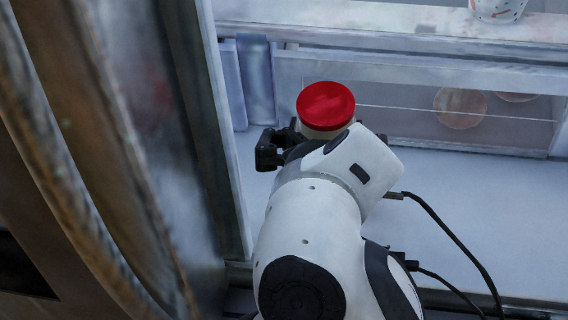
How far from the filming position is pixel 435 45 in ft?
2.844

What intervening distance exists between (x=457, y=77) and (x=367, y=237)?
0.747 ft

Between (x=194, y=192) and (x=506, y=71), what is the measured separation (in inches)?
15.45

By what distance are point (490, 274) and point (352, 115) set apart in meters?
0.270

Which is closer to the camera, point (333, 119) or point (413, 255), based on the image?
point (333, 119)

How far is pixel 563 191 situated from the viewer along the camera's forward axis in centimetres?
97.2

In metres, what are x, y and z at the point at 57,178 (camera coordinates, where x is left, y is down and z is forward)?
(0.133, 0.011, 0.444)

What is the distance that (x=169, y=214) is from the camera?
0.626 meters

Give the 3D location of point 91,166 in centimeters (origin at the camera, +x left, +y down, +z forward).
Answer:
(14.1, 0.4, 55.0)

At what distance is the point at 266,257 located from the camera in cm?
58.0

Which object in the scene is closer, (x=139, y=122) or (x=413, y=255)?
(x=139, y=122)

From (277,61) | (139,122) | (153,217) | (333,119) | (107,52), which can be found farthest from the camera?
(277,61)

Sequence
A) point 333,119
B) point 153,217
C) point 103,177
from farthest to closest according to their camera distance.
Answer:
point 333,119
point 153,217
point 103,177

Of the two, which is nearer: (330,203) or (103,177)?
(103,177)

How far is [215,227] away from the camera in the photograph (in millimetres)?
826

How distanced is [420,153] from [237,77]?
0.884ft

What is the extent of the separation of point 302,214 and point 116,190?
0.148 m

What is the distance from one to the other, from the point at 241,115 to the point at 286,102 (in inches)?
2.88

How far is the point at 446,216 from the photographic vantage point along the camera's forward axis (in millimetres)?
960

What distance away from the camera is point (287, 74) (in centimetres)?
92.2

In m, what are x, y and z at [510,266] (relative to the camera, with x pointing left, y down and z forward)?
(-0.276, 0.130, 0.918)

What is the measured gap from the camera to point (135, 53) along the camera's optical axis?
500mm

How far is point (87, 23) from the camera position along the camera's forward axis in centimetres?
42.1
